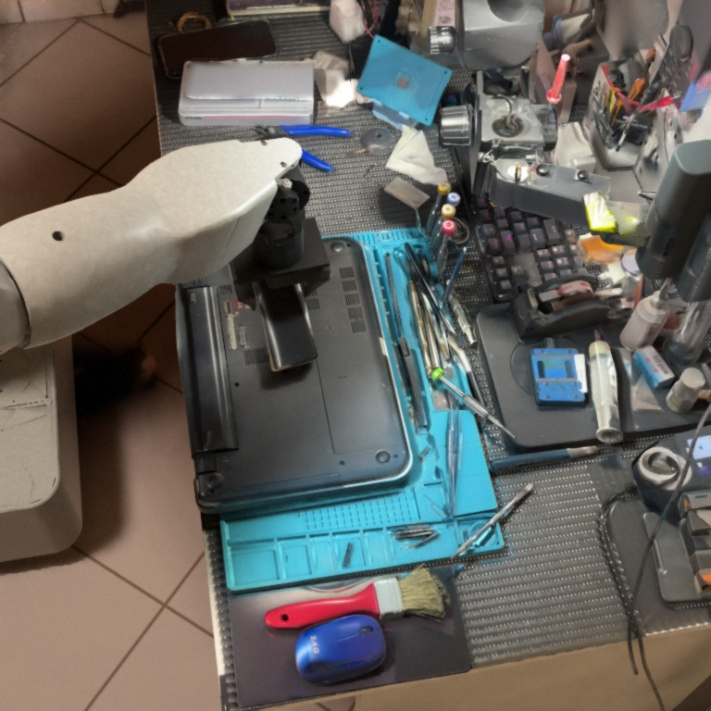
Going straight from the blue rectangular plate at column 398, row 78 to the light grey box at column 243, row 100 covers 8.4 inches.
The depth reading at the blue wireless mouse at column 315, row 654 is 41.5 inches.
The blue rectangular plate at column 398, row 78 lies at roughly 56.8 inches from the camera.
